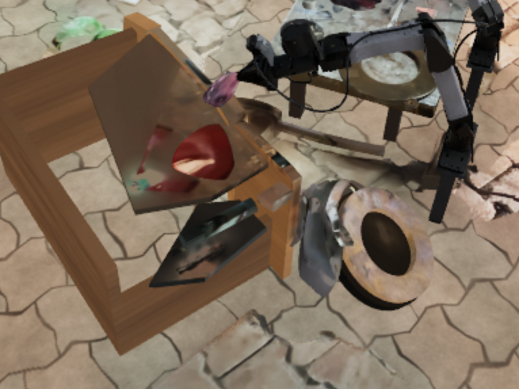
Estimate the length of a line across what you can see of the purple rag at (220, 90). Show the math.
Actual size ~ 10.7 cm
Endpoints: (208, 103), (237, 75)
Size in the image = sqrt((237 - 208)**2 + (103 - 75)**2) = 40 px
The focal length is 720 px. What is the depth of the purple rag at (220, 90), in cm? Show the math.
Depth = focal length * actual size / size in the image = 720 * 10.7 / 40 = 192.6 cm
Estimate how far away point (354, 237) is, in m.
1.985
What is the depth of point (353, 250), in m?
1.959
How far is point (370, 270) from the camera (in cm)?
195.9
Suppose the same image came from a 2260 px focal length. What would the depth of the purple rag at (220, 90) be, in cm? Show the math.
Depth = focal length * actual size / size in the image = 2260 * 10.7 / 40 = 604.5 cm
